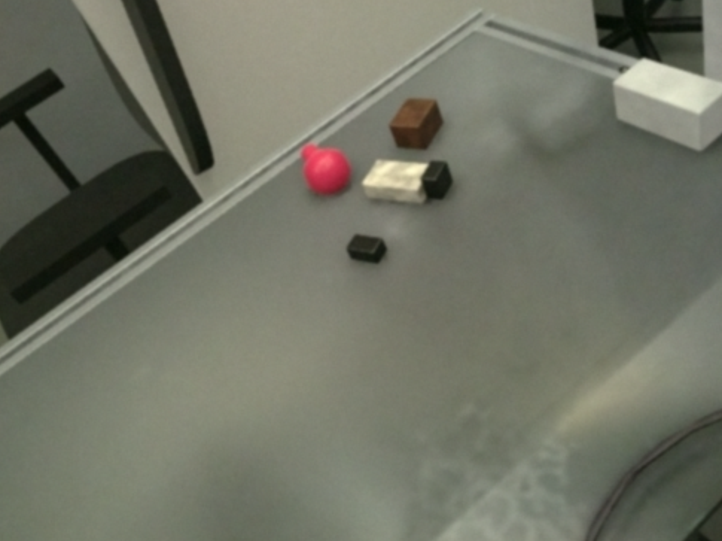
The cream white block at pixel (393, 173) sits deeper in the scene than pixel (628, 528), by 29.5cm.
The z-distance from the camera to pixel (640, 46) is 189.5cm.
In the comparison between pixel (369, 346) and the small pink toy at pixel (329, 169), the closer to the camera is pixel (369, 346).
Pixel (66, 303) sits 87.9cm from the camera.
The distance from the camera to the small brown box at pixel (407, 122) is 82.8cm.
The distance from the small brown box at pixel (407, 122) to the cream white block at pixel (393, 173) is 7.0cm.
Pixel (54, 459) is farther from the camera than pixel (536, 343) by 9.5cm.
The distance from pixel (66, 303) to the small pink toy at pixel (329, 169) is 34.7cm.
